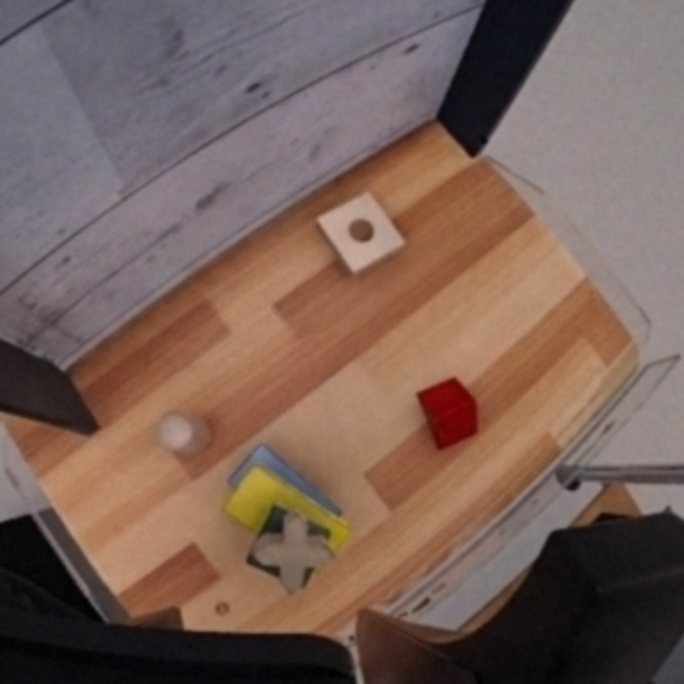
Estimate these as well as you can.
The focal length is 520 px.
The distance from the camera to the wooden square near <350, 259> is 323 mm.
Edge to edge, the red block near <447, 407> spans 32 mm.
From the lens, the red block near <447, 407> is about 300 mm away.
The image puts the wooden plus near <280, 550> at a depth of 190 mm.
